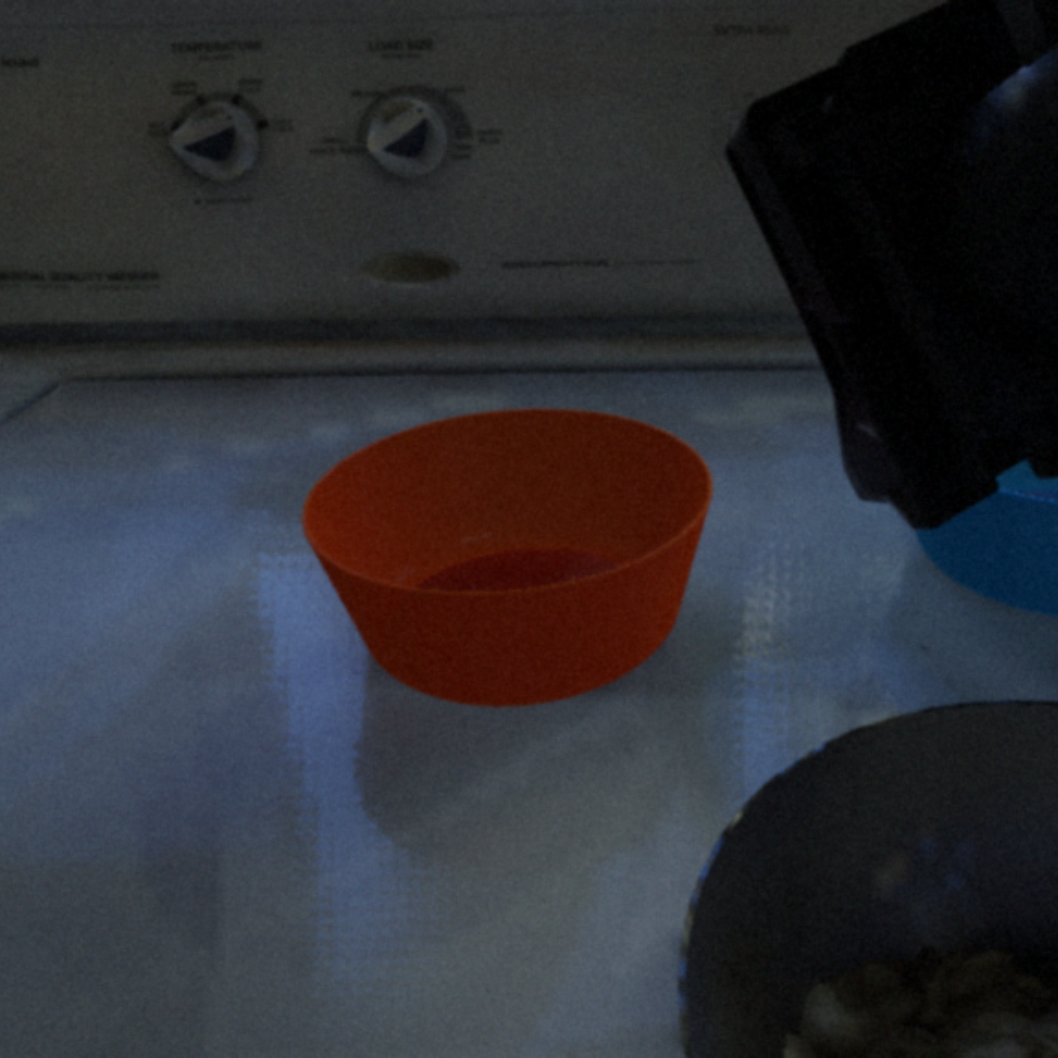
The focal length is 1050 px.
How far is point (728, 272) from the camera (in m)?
0.526
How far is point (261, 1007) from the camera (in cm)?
21.2
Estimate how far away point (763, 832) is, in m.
0.175
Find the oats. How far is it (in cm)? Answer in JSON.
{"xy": [908, 989], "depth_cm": 19.0}
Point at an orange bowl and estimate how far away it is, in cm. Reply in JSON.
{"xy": [575, 522], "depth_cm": 37.2}
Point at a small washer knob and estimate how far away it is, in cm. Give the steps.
Location: (215, 146)
Endpoints: (192, 114), (247, 169)
Size in the image = sqrt((247 - 192)^2 + (169 - 114)^2) = 78 px
Physical size: about 3.9 cm
Depth = focal length * physical size / size in the image = 1050 * 3.9 / 78 = 52.5 cm
